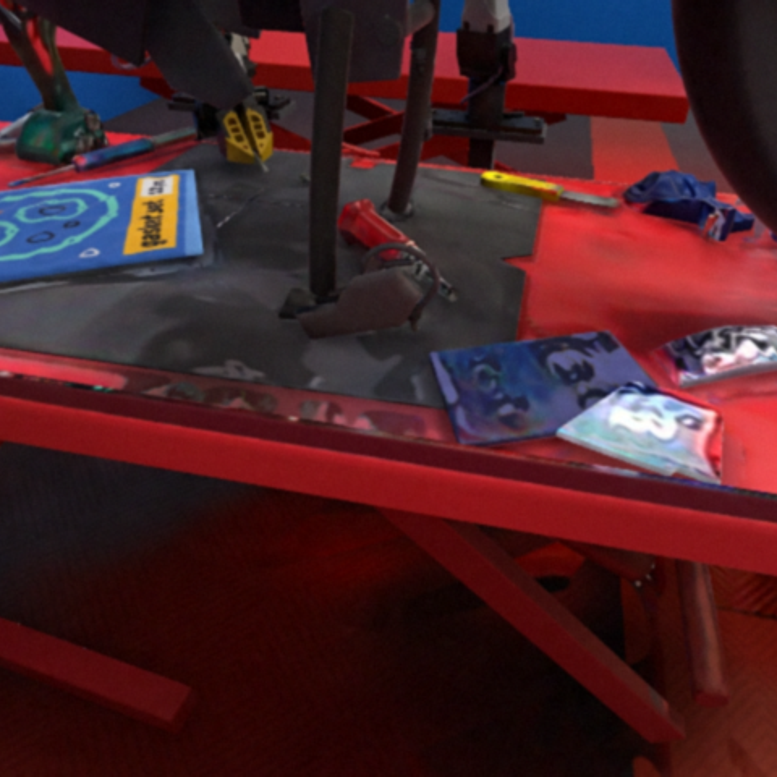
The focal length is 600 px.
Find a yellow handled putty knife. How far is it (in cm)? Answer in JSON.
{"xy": [543, 188], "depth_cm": 77.3}
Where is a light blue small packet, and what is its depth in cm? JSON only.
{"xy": [695, 433], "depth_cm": 42.0}
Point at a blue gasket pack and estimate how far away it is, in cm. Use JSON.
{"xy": [148, 227], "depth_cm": 64.8}
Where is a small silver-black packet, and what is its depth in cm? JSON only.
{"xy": [772, 343], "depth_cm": 51.1}
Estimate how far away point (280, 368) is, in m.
0.477
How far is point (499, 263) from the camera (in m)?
0.631
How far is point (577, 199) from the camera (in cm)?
76.0
